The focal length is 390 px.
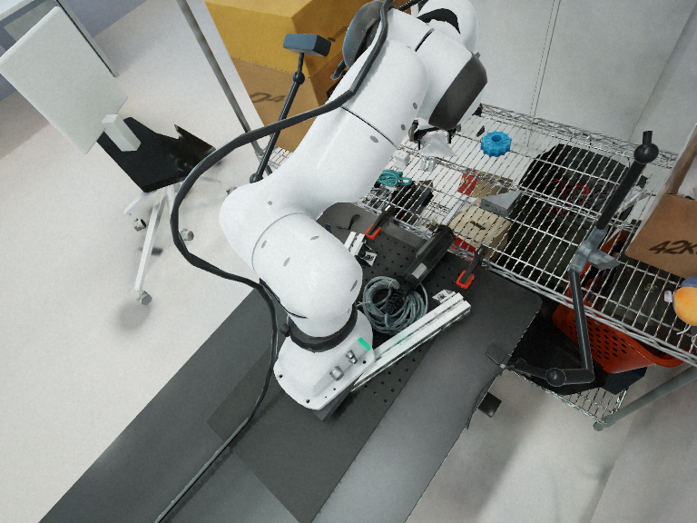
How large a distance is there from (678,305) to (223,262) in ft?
6.025

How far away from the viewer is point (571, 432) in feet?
4.350

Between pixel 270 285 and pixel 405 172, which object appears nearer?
pixel 270 285

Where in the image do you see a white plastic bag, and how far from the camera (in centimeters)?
(439,145), 114.7 centimeters

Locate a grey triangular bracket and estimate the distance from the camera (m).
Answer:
(495, 206), 1.005 m

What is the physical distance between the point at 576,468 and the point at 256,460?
1093 mm

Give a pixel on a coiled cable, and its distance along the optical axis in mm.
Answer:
[390, 282], 898 mm

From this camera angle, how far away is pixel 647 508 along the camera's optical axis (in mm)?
903

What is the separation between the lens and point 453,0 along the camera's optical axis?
56.6 cm

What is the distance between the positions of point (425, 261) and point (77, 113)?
1729 mm

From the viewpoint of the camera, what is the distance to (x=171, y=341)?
6.068ft

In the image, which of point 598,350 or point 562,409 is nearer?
point 598,350

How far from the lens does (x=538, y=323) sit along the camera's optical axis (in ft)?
3.757

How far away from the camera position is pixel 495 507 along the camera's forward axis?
125.9 cm

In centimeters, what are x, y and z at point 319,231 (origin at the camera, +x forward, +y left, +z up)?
(49.5, 3.8, 3.8)

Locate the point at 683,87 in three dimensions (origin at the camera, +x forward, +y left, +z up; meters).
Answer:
(1.395, -1.210, 0.627)

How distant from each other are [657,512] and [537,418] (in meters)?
0.519

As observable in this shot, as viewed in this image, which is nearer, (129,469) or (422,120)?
(129,469)

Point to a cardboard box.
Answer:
(664, 229)

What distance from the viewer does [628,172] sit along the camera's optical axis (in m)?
0.549

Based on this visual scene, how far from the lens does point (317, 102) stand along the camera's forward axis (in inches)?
39.75
